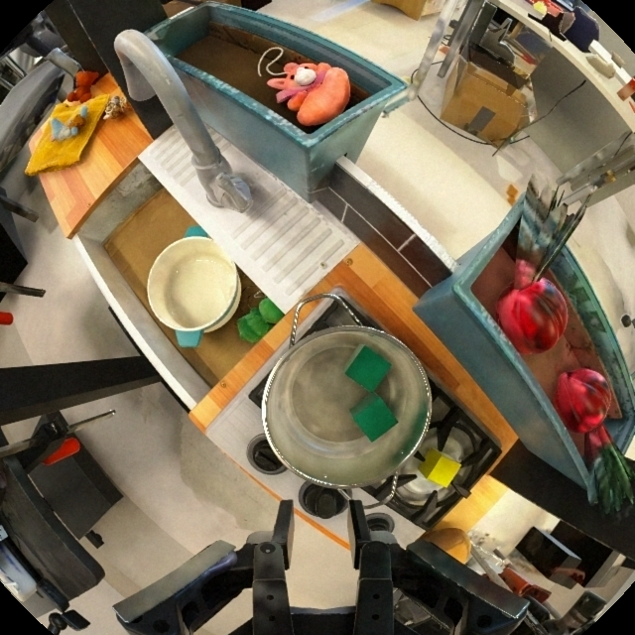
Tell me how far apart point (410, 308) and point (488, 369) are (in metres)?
0.130

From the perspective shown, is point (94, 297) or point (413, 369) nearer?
point (413, 369)

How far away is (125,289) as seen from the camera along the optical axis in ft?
1.179

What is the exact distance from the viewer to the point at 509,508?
33.19 inches

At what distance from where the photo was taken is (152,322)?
0.365 m

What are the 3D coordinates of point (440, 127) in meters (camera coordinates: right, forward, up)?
(0.527, 0.954, 0.817)

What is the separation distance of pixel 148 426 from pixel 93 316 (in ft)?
1.540

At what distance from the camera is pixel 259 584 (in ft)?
0.212

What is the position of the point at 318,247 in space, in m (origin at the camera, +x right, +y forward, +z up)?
(0.002, 0.306, 0.077)

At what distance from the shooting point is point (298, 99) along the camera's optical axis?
0.570ft

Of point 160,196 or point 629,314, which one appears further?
point 629,314

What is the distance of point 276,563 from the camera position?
0.080 metres

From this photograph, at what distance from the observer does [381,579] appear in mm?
67

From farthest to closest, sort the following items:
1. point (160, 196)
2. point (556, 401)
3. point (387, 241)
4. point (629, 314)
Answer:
point (629, 314) > point (160, 196) > point (387, 241) > point (556, 401)

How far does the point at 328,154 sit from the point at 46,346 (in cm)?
138.6

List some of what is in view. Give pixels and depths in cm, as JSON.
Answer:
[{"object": "red vegetable", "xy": [519, 304], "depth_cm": 14.4}, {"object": "plush toy", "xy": [75, 123], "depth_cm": 26.9}, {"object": "yellow cube", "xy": [437, 460], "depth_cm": 24.3}, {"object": "gray faucet spout", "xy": [149, 68], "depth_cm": 11.1}]

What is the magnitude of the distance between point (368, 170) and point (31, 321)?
5.297ft

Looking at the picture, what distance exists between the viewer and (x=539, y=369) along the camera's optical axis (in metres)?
0.175
